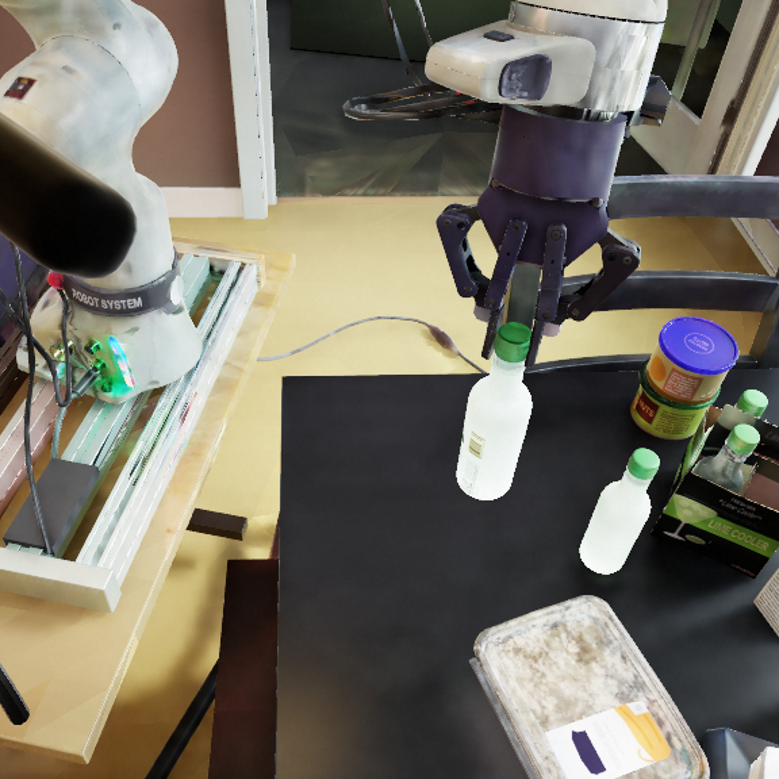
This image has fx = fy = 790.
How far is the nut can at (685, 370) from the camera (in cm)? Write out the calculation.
Actual span ≈ 10.4 cm
Opposite edges: (671, 400), (710, 321)
Span in pixels = √((710 - 671)² + (400 - 321)²) = 88 px
Depth = focal length · actual span / span in pixels = 790 · 10.4 / 88 = 93.4 cm
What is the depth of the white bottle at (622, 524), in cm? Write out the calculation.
Actual span ≈ 4.6 cm
Opposite edges: (595, 511), (639, 532)
Span in pixels = √((639 - 595)² + (532 - 511)²) = 49 px
Depth = focal length · actual span / span in pixels = 790 · 4.6 / 49 = 74.2 cm
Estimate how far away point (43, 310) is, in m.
0.929
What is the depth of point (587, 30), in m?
0.423
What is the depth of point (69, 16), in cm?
71.5
